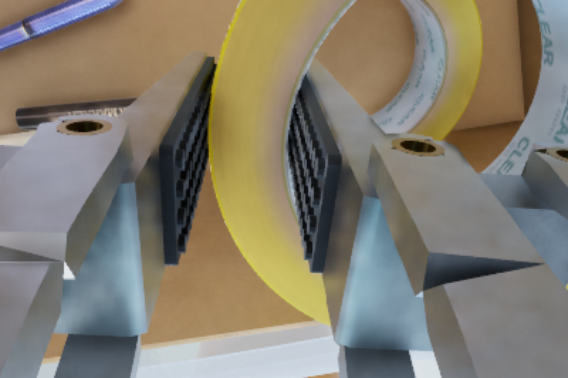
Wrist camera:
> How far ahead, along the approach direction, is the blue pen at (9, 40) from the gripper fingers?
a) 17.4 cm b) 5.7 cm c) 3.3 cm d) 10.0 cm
a)
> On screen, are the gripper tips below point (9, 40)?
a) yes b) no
a)
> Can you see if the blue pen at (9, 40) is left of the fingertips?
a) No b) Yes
b)
